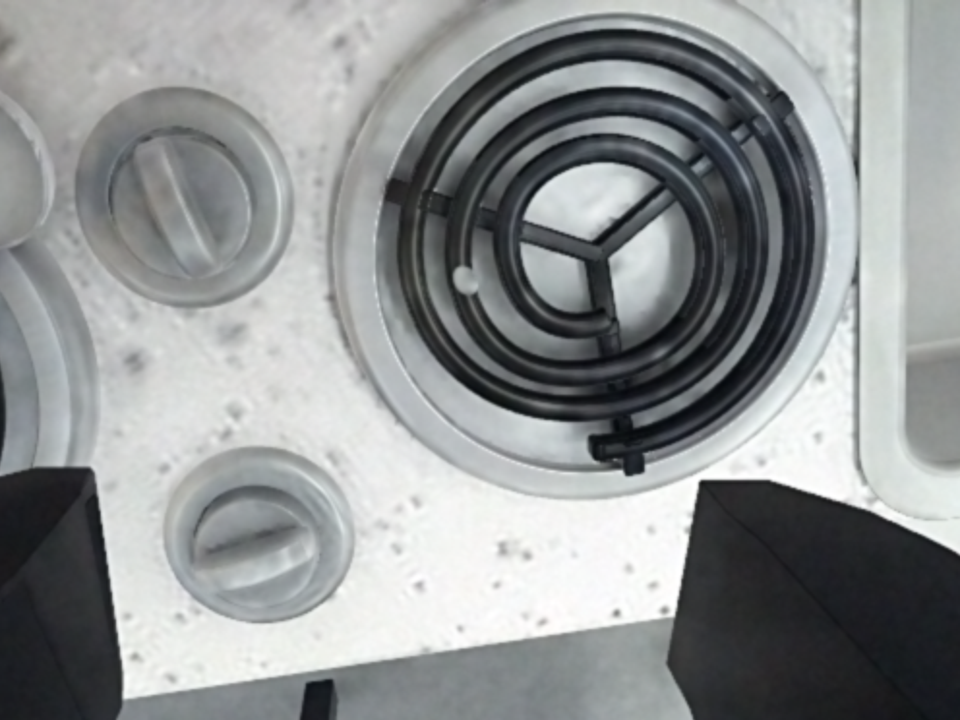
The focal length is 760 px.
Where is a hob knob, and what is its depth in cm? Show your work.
Position in the image: (188, 182)
Opposite edges: (112, 208), (257, 208)
Span in the image = 257 - 112 = 145 px
True span ≈ 3.5 cm
Depth = focal length * true span / span in the image = 760 * 3.5 / 145 = 18.3 cm
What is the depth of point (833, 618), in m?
0.048
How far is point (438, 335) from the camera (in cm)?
18.9
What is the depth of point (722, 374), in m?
0.206
